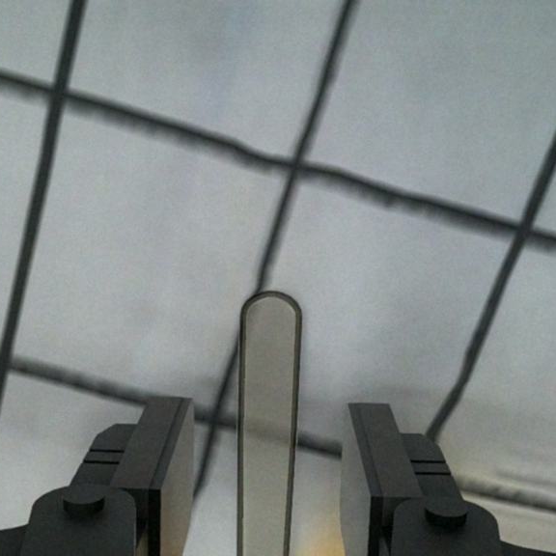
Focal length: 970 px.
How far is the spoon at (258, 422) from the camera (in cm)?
15.9
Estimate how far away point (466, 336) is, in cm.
16.2
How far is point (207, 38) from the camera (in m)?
0.143
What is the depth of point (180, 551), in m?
0.145
